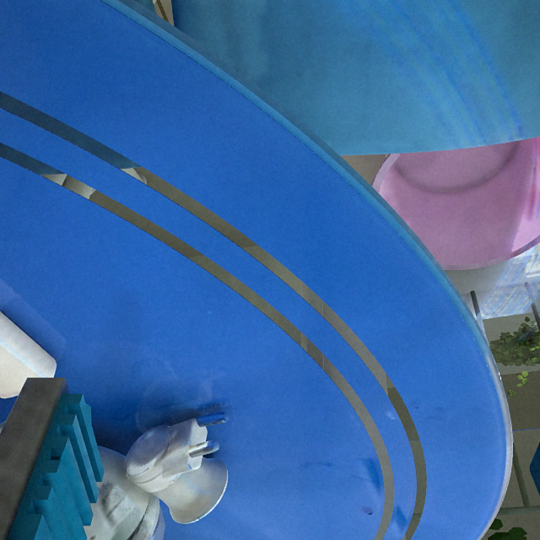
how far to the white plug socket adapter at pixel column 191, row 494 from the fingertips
Distance from the fingertips to the white plug socket adapter: 266mm.
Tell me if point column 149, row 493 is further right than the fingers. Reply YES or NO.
NO
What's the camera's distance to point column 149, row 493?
From the look of it, point column 149, row 493 is 348mm from the camera.
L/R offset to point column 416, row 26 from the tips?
The left/right gap between the gripper fingers and point column 416, row 26 measures 108mm to the right.
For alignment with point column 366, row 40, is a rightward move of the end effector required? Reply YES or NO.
YES
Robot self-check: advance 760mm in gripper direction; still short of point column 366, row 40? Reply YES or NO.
NO
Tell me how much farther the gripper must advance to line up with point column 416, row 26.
Counting only the direction the gripper points, point column 416, row 26 is ahead of the jaw tips by 430mm.
